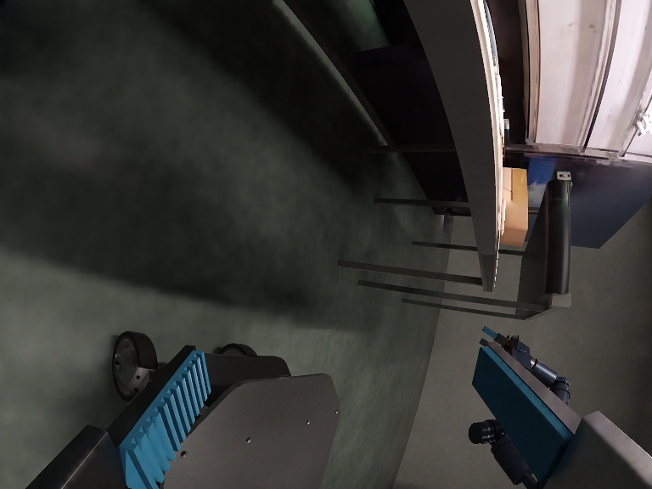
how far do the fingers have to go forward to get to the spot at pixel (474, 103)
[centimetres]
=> 14.8 cm or so.
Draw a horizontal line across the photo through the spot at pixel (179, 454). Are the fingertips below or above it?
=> The fingertips appear above the spot at pixel (179, 454) in the photo.
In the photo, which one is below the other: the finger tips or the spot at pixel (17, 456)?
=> The spot at pixel (17, 456) appears below the finger tips in the photo.
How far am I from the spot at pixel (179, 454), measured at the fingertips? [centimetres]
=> That's about 40.8 cm.
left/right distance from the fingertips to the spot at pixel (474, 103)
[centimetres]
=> 11.6 cm to the right or so.
